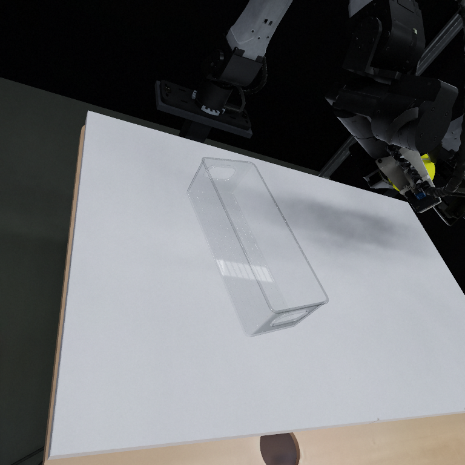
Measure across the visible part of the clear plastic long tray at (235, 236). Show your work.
True size ≈ 26.3 cm
Edges: (198, 168), (286, 328)
Apparent size = √((286 − 198)² + (328 − 168)²) = 183 px
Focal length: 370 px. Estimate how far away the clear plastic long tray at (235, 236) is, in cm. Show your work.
Depth = focal length × true size ÷ apparent size = 370 × 26.3 ÷ 183 = 53.2 cm
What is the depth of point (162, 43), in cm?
153.4
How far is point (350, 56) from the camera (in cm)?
42.9
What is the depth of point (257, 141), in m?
2.06
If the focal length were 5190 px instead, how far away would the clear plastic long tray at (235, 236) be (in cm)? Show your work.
Depth = focal length × true size ÷ apparent size = 5190 × 26.3 ÷ 183 = 745.9 cm
